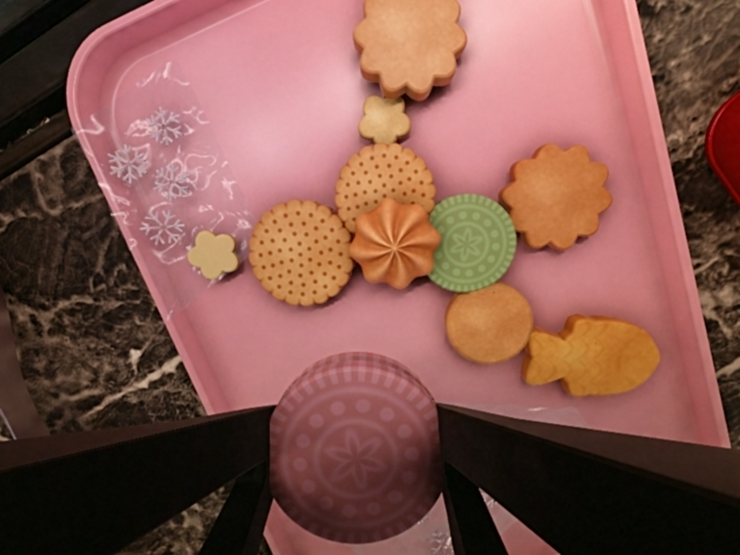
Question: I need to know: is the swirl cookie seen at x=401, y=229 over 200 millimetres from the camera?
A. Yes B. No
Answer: B

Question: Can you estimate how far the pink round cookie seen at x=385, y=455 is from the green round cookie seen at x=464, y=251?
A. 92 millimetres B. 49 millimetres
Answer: A

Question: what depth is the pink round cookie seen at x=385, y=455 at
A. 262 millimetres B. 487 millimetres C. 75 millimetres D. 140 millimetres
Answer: C

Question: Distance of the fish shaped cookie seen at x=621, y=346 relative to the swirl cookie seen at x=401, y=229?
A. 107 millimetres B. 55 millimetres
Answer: A

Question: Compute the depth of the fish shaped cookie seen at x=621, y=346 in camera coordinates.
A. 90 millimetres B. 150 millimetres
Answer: B

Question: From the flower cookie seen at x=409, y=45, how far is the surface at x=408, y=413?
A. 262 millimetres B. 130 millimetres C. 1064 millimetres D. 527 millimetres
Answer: B

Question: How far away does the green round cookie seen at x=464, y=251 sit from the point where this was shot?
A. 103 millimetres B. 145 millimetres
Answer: B

